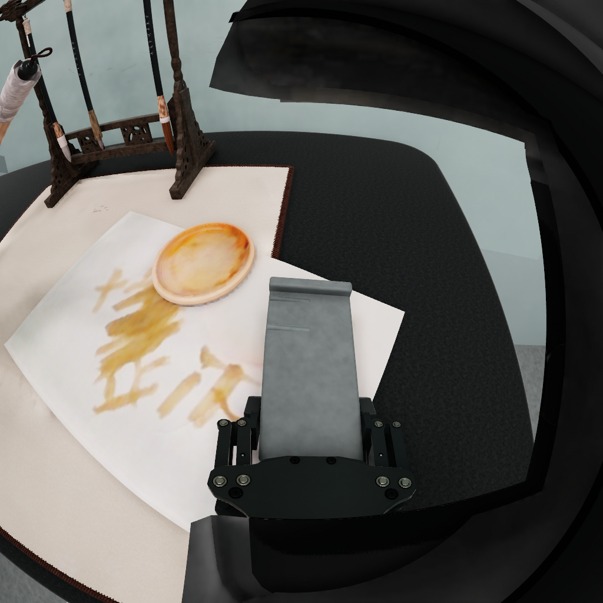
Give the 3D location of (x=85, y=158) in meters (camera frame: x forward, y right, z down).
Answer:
(0.351, -0.348, -0.230)

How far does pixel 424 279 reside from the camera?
0.908ft

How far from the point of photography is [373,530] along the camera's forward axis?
1.6cm

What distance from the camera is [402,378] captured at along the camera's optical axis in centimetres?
21.6

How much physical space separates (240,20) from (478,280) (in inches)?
13.01

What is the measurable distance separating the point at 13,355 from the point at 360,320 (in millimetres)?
350

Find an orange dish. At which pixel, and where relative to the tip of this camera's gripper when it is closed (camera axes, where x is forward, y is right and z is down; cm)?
(203, 260), offset (9.5, -9.9, -10.4)

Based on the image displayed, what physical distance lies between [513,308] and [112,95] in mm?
1301

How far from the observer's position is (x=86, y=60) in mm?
345

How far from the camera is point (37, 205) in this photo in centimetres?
36.4

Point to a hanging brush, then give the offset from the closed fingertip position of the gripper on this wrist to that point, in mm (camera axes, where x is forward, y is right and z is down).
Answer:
[161,108], offset (108, -178, -305)

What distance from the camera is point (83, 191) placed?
0.374 metres

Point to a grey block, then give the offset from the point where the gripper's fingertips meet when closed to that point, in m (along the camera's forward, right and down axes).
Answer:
(314, 325), offset (0.013, 0.003, -0.050)

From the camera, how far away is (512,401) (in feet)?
0.657

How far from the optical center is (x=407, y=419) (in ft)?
0.646

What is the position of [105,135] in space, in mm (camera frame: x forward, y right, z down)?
(499, -446, -376)

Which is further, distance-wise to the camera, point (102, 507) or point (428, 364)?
point (428, 364)

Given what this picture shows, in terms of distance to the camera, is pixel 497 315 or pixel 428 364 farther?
pixel 497 315

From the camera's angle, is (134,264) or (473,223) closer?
(134,264)

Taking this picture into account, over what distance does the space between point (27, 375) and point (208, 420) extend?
0.639ft
